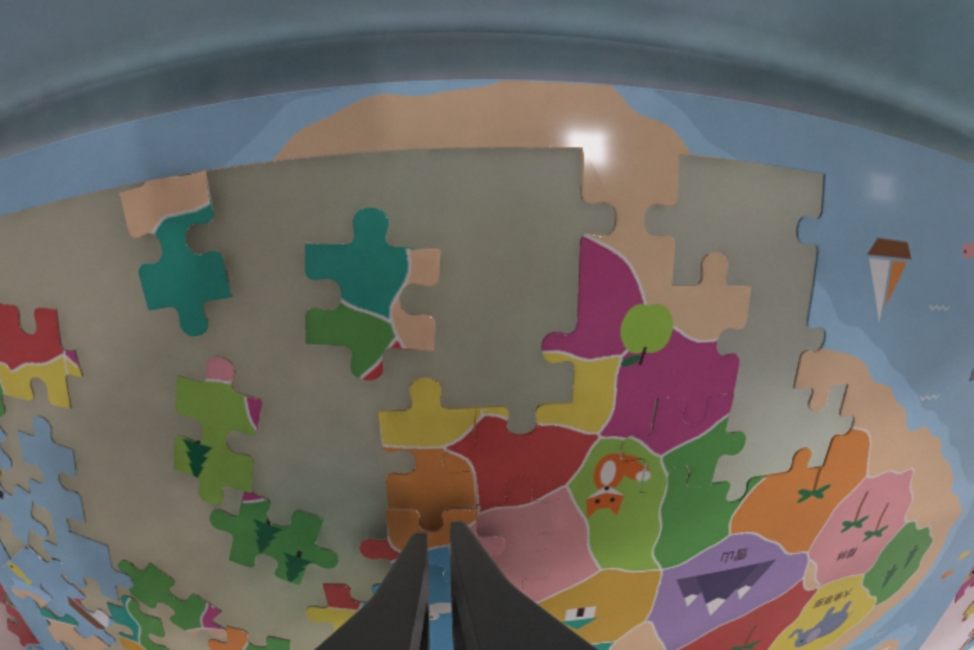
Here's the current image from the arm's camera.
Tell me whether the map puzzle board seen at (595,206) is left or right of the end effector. right
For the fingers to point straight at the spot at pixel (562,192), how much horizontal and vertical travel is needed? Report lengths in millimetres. right by 24 mm, up by 74 mm
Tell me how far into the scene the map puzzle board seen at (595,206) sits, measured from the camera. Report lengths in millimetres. approx. 98 mm
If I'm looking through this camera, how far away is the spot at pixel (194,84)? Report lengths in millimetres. approx. 86 mm
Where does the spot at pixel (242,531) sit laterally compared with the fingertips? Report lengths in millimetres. left by 52 mm
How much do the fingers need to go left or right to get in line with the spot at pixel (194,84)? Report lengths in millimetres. left by 48 mm
